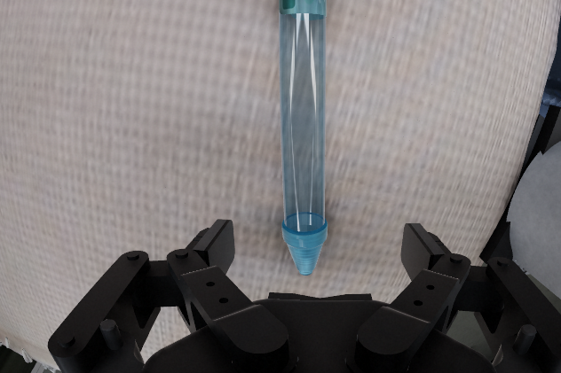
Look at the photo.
**Up-down offset from the TCP line to the point at (x=45, y=29), per the wrist camera? Round it.**
Move 5 inches up.

**lateral offset of the point at (x=45, y=29) from the gripper fingers? Round it.**
About 8 inches to the left.

**Looking at the image, is the point at (x=366, y=132) situated on the gripper's left or right?**
The point at (x=366, y=132)? right.

**How far are the gripper fingertips from the point at (x=525, y=111)? Round it.**
My estimate: 9 inches.

**What is the distance between the camera and the point at (x=366, y=132)? Round it.**
It's 8 inches away.

